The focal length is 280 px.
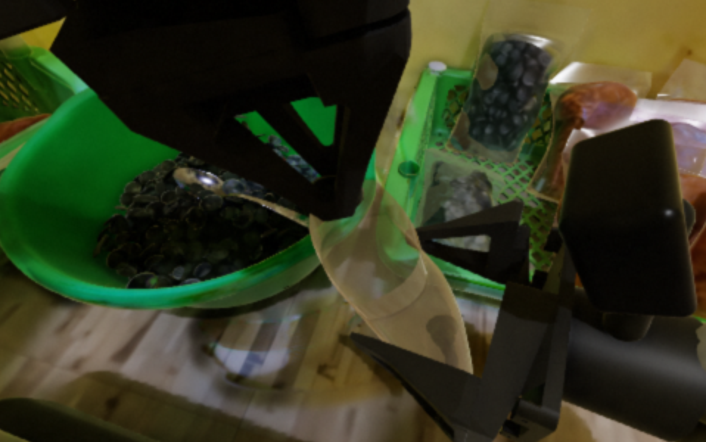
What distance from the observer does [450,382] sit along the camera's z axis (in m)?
0.112

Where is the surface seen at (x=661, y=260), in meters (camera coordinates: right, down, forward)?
(0.073, 0.010, 0.064)

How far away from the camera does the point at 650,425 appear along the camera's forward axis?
0.342 feet

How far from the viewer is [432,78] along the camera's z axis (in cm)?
48.3

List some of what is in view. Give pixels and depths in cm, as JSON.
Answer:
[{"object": "filled black food bag", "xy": [507, 109], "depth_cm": 45.3}, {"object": "green plastic bowl", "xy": [52, 205], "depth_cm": 28.1}]

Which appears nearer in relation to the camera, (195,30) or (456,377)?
(195,30)

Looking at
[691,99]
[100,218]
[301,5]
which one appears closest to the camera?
[301,5]

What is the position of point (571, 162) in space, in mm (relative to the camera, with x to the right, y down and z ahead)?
(68, -17, 88)

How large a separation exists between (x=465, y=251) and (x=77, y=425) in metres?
0.293

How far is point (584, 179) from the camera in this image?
3.10 inches

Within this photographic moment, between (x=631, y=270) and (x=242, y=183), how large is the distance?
368 millimetres

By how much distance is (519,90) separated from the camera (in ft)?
1.440

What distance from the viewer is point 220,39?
5.6 cm

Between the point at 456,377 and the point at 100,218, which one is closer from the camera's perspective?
the point at 456,377

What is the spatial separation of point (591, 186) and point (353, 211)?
3.11 inches

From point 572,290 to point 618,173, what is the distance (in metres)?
0.075

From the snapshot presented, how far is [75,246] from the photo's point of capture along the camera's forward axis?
272 millimetres

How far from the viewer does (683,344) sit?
0.103m
